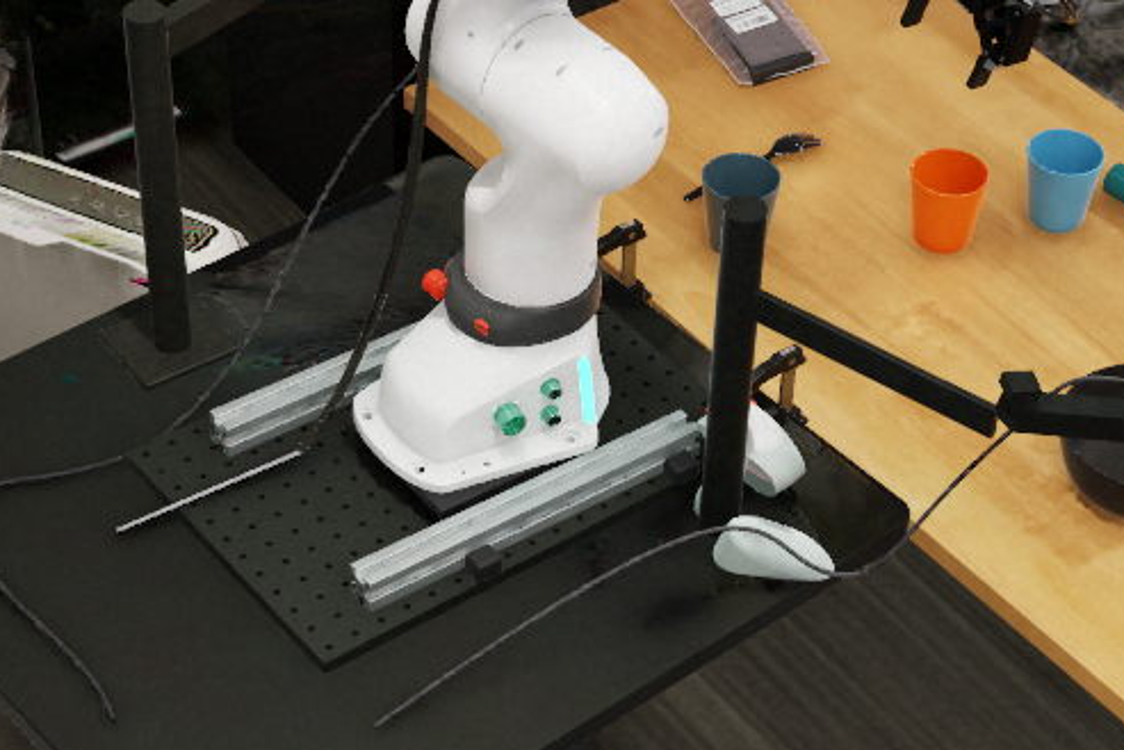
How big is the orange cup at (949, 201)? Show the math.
True size: about 10.3 cm
Opposite edges: (949, 148), (949, 253)
Size in pixels = 253 - 148 = 105 px
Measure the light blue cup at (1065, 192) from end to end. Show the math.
True size: about 10.1 cm
Opposite edges: (1065, 130), (1065, 231)
Size in pixels = 231 - 130 = 101 px
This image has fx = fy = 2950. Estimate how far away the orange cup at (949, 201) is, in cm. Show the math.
Depth = focal length * true size / size in pixels = 2950 * 10.3 / 105 = 289.4 cm
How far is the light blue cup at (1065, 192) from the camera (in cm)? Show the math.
Depth = focal length * true size / size in pixels = 2950 * 10.1 / 101 = 295.0 cm
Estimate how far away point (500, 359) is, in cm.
244.5
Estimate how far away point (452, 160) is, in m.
2.87
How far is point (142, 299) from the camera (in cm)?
269.1
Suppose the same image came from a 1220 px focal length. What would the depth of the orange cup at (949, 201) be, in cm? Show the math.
Depth = focal length * true size / size in pixels = 1220 * 10.3 / 105 = 119.7 cm
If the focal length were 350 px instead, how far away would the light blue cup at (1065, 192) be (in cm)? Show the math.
Depth = focal length * true size / size in pixels = 350 * 10.1 / 101 = 35.0 cm
